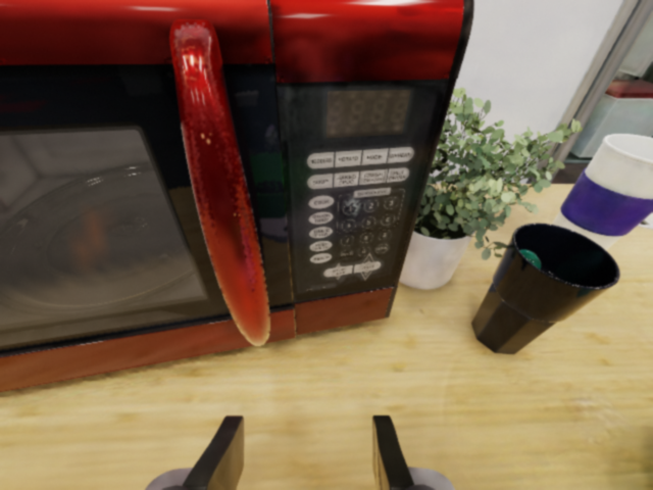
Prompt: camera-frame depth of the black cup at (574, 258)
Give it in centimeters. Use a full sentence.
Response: The depth of the black cup at (574, 258) is 26.3 centimeters.

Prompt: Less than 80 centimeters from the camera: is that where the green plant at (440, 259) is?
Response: yes

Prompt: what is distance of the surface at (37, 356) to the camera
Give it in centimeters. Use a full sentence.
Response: In camera coordinates, the surface at (37, 356) has a depth of 22.3 centimeters.

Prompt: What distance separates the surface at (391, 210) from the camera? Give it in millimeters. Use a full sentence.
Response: The estimated depth of the surface at (391, 210) from the camera is 213 millimeters.

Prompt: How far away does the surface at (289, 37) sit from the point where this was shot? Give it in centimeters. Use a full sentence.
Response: The surface at (289, 37) lies at roughly 13.0 centimeters from the camera.

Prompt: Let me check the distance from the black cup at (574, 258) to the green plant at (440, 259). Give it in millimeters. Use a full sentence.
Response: Taking depth into account, the black cup at (574, 258) and the green plant at (440, 259) are 118 millimeters apart.

